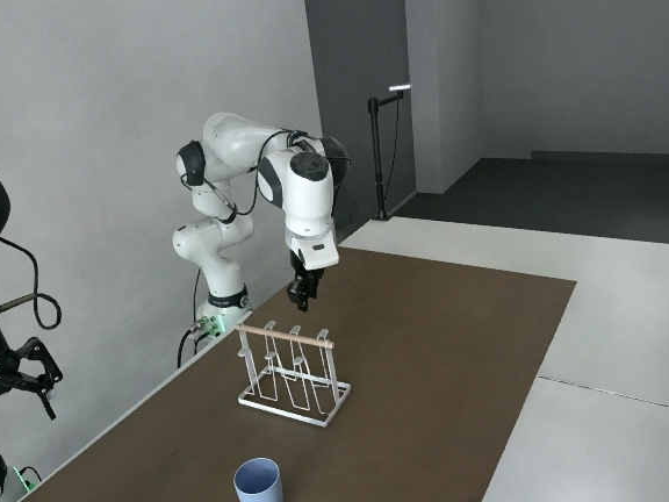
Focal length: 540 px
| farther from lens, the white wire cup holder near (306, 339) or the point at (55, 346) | the point at (55, 346) |
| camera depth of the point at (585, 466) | 0.99 m |
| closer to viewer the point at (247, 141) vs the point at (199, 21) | the point at (247, 141) |
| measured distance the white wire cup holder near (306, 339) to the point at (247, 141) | 0.44 m |
